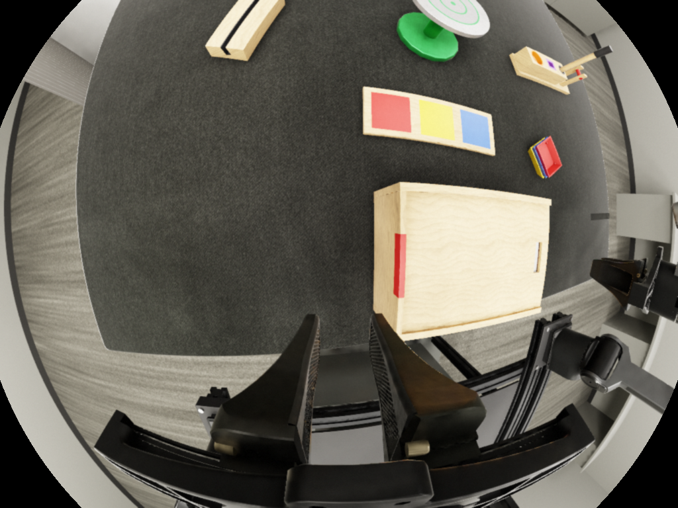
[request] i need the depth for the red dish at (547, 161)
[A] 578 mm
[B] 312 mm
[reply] [B]
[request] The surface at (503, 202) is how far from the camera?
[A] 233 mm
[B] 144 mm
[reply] [A]
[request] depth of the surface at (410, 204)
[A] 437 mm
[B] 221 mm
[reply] [B]
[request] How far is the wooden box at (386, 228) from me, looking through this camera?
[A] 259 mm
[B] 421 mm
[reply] [A]
